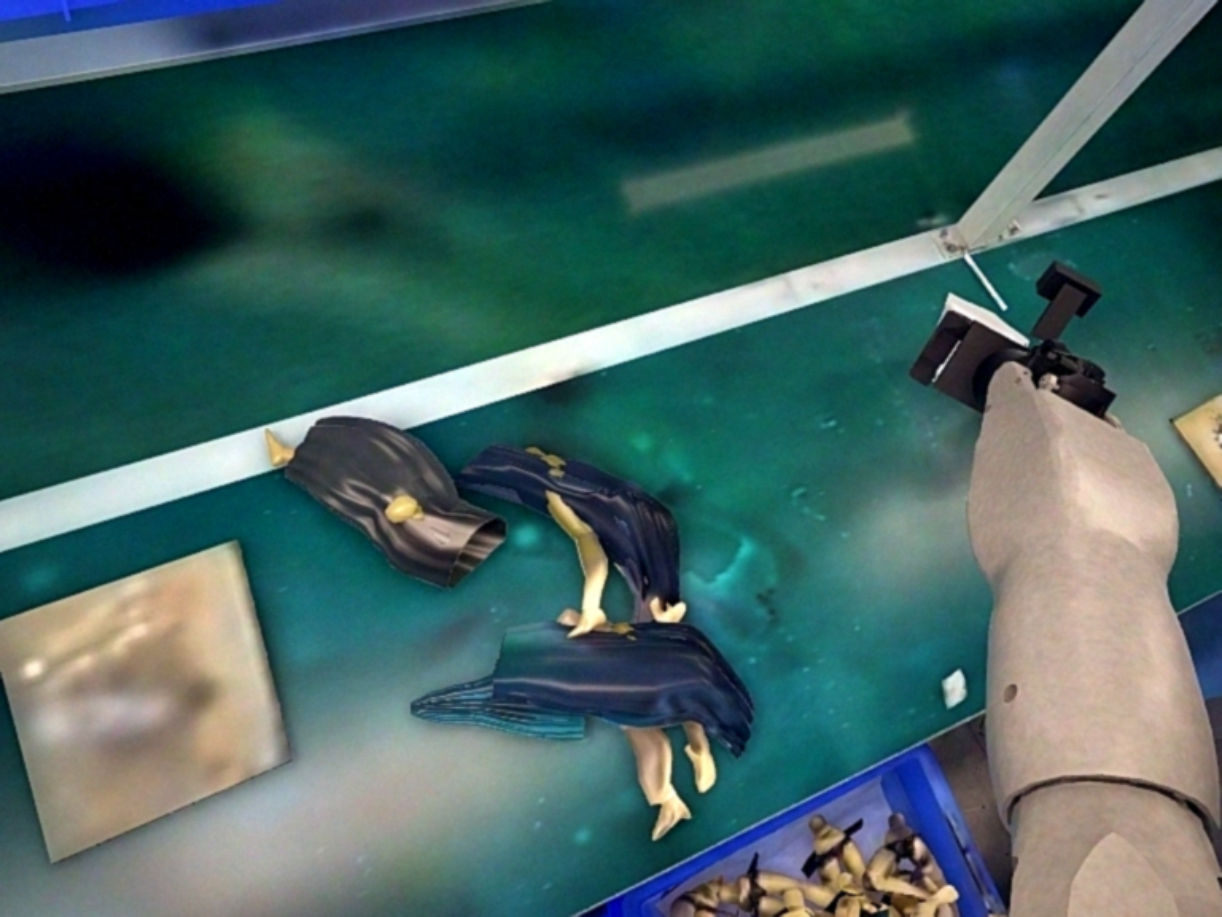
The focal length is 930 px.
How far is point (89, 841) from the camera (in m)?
0.619
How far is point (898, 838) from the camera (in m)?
1.102
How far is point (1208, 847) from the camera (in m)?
0.409
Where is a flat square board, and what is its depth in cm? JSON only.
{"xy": [112, 675], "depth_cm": 65.9}
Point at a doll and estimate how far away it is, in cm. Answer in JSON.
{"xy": [390, 484], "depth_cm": 69.5}
